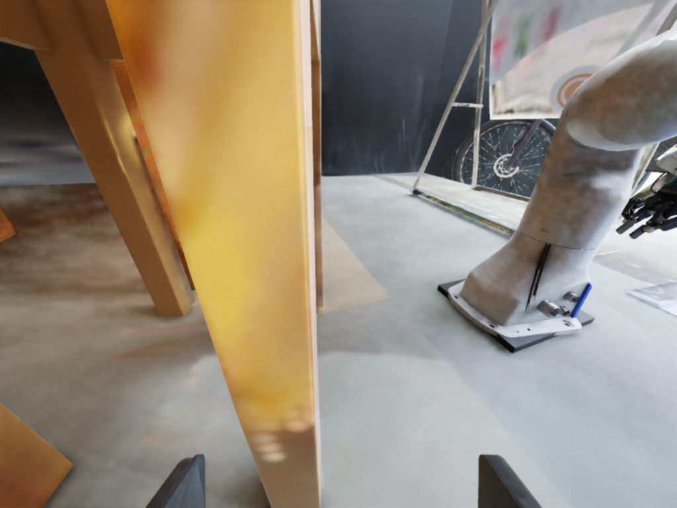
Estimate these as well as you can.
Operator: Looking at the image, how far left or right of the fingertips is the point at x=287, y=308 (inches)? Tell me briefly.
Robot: Just about 0.8 inches to the left.
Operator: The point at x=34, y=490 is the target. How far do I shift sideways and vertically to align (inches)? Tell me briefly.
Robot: Shift 10.4 inches to the left and 5.4 inches down.
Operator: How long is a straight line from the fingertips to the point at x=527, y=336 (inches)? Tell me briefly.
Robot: 16.7 inches, roughly.
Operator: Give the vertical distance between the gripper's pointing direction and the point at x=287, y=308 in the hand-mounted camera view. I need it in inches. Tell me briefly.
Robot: 2.0 inches up in the tool frame.
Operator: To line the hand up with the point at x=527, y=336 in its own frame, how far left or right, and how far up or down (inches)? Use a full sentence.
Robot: The gripper should go 12.0 inches to the right and 2.7 inches down.
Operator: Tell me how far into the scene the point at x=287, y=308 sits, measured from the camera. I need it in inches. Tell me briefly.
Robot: Its depth is about 3.6 inches.
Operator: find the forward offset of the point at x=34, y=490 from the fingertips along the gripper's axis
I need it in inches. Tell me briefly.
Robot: 4.4 inches along the approach axis.
